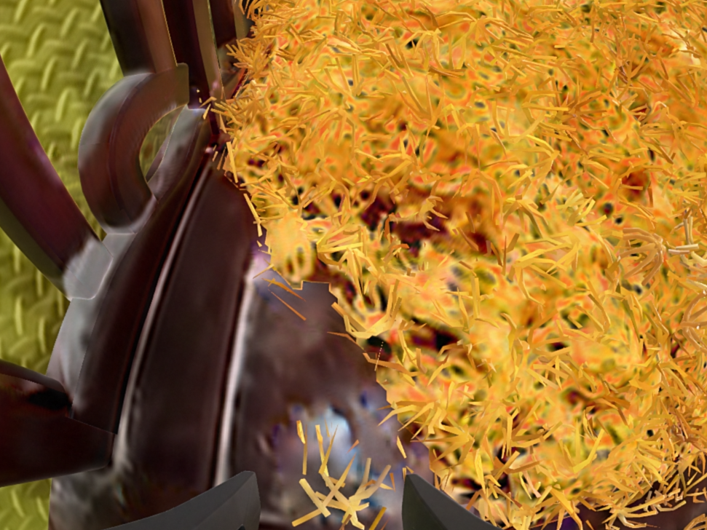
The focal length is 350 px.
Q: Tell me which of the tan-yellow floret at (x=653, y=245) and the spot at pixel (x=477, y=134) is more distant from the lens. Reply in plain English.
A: That's the spot at pixel (x=477, y=134).
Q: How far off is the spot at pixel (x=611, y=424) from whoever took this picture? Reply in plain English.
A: Approximately 4.2 in.
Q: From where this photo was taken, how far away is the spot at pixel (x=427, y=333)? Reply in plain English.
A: Approximately 5.4 in.
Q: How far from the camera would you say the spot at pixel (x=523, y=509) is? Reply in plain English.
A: Somewhere near 4.1 in.
